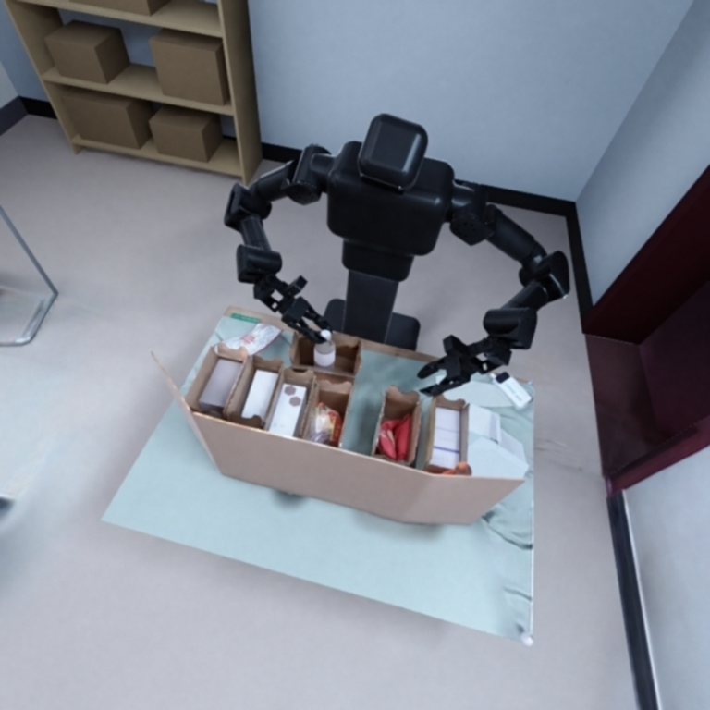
- the brown cardboard box at 427,440 distance from the spot at pixel 696,623: 1.04 meters
- the clear water bottle at 327,358 distance to camera: 1.39 meters
- the white sheet at 478,423 camera range: 1.45 meters
- the light green tablecloth at 174,507 camera depth: 1.26 meters
- lens-to-large brown cardboard sheet at 331,479 distance: 1.12 meters
